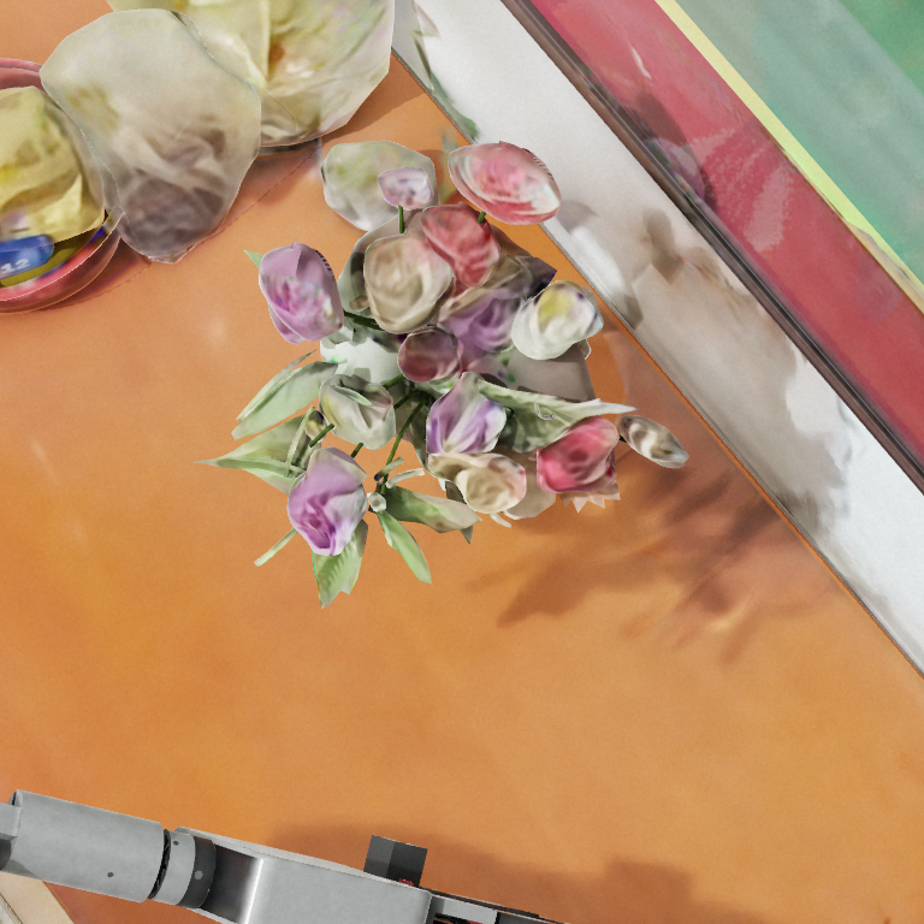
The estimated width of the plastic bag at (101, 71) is 0.12 meters.
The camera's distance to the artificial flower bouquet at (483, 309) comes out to 1.85 meters.
